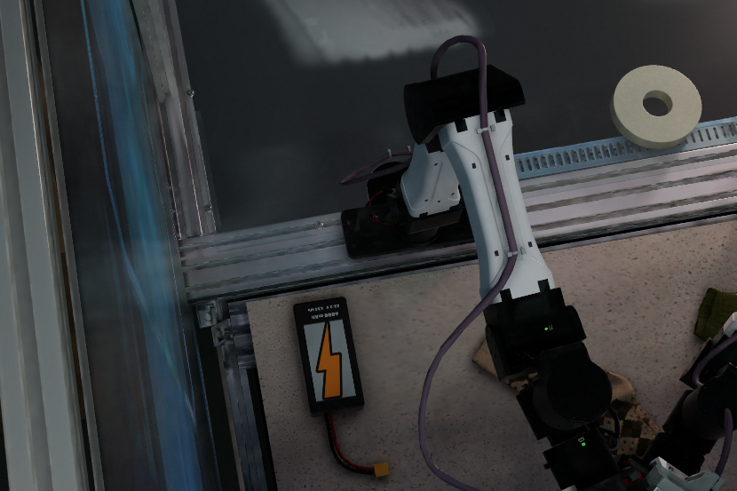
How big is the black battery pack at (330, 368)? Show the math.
Physical span ≈ 15.4 cm
Opposite edges: (319, 300), (338, 413)
Span in the image = sqrt((338 - 319)^2 + (413 - 300)^2) = 115 px
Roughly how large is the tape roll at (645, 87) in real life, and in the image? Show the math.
Physical span ≈ 12.2 cm
Opposite edges: (615, 87), (695, 126)
Span in the image = sqrt((695 - 615)^2 + (126 - 87)^2) = 89 px
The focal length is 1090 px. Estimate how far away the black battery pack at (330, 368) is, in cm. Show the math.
Depth = focal length * physical span / span in the image = 1090 * 15.4 / 115 = 146.0 cm
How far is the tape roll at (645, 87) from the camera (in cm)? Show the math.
Depth = focal length * physical span / span in the image = 1090 * 12.2 / 89 = 149.4 cm
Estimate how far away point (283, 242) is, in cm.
150.9
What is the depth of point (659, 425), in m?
1.414
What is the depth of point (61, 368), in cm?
49.0
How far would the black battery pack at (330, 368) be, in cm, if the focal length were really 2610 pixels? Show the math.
Depth = focal length * physical span / span in the image = 2610 * 15.4 / 115 = 349.5 cm
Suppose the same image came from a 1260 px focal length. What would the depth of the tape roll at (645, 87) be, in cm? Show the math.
Depth = focal length * physical span / span in the image = 1260 * 12.2 / 89 = 172.7 cm
